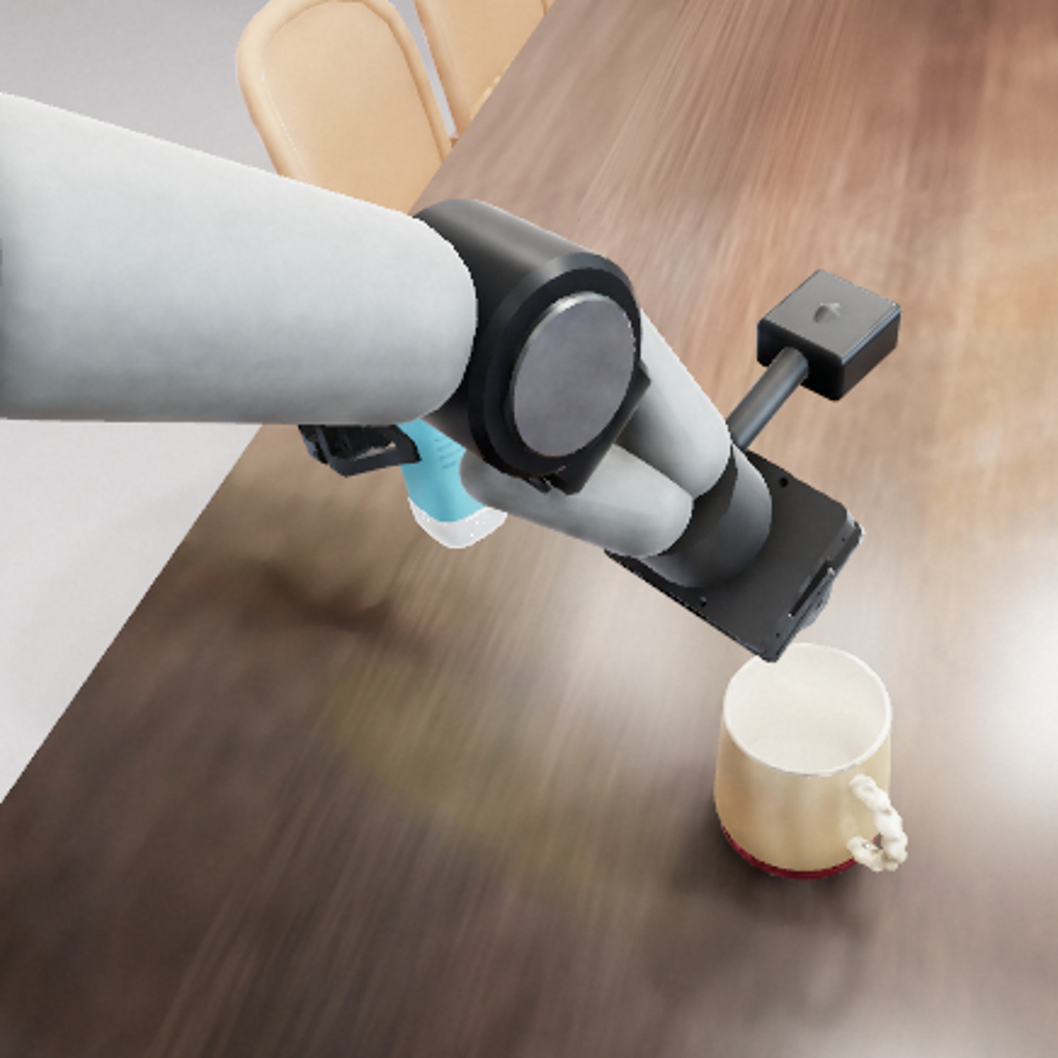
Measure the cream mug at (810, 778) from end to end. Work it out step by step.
Physical size ~ 11.8 cm
Opposite edges: (810, 643), (810, 871)
Size in pixels = 871 - 643 = 228 px
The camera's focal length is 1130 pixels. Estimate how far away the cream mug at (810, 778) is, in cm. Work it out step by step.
Depth = focal length * physical size / size in pixels = 1130 * 11.8 / 228 = 58.5 cm
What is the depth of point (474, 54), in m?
2.060
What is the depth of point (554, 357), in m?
0.298
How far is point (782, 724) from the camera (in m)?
0.640
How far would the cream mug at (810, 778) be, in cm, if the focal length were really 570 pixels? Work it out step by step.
Depth = focal length * physical size / size in pixels = 570 * 11.8 / 228 = 29.5 cm
